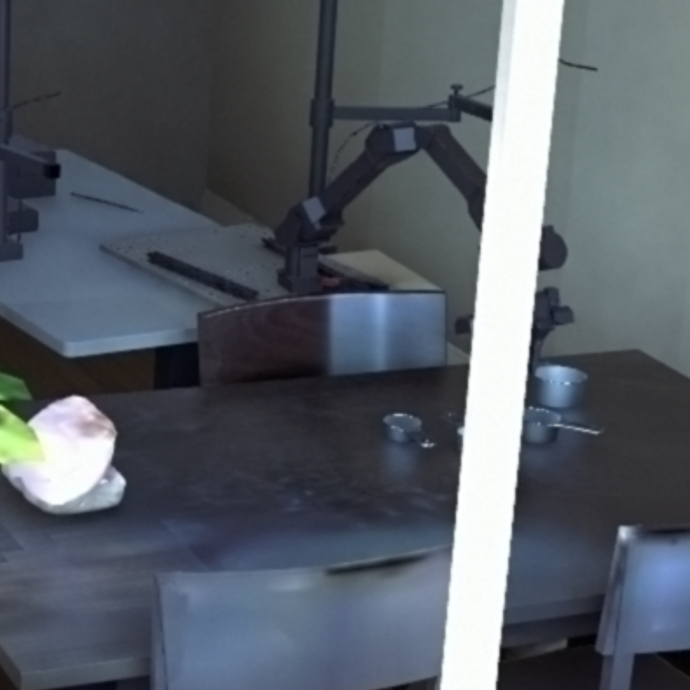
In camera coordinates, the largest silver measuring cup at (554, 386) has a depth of 3.8 metres.
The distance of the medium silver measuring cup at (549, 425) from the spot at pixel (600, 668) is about 0.4 metres.
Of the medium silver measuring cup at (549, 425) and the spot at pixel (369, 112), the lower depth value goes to the medium silver measuring cup at (549, 425).
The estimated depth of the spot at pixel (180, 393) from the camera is 3.7 metres.
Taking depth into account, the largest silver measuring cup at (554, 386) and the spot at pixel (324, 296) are 0.4 metres apart.
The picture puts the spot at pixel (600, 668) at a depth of 3.6 metres.
